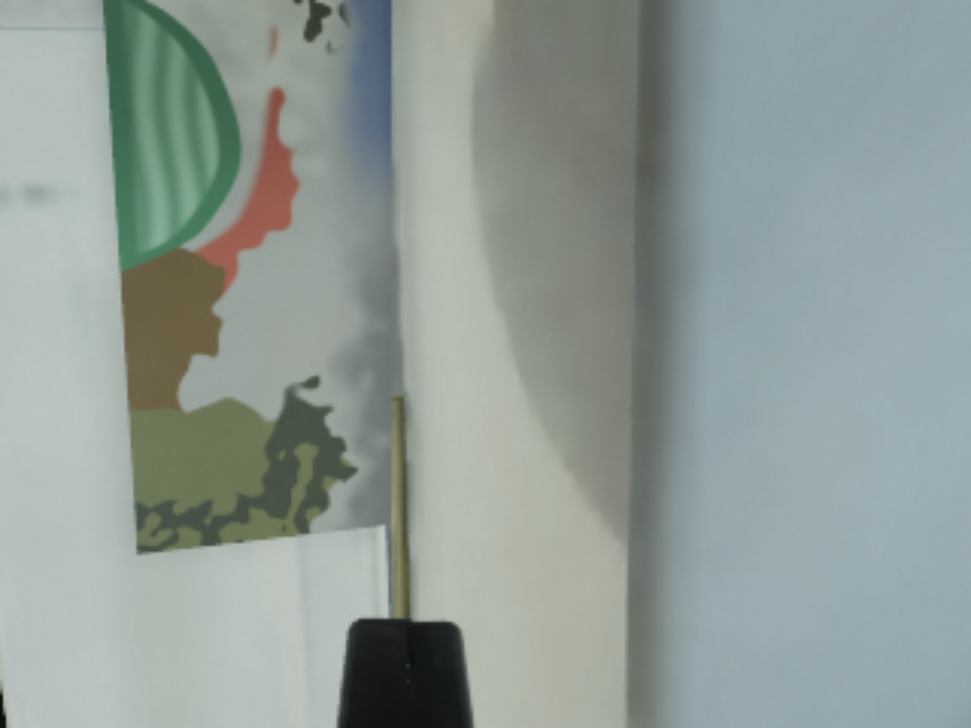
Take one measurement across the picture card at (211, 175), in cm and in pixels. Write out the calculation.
True size ≈ 7.6 cm
Opposite edges: (113, 175), (391, 175)
Size in the image = 391 - 113 = 278 px
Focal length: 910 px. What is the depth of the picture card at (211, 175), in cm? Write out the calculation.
Distance from the camera = focal length · true size / size in the image = 910 · 7.6 / 278 = 24.9 cm
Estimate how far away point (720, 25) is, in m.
0.102
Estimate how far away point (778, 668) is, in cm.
12.3
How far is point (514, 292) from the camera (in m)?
0.195
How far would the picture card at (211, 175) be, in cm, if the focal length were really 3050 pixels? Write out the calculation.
Distance from the camera = focal length · true size / size in the image = 3050 · 7.6 / 278 = 83.4 cm
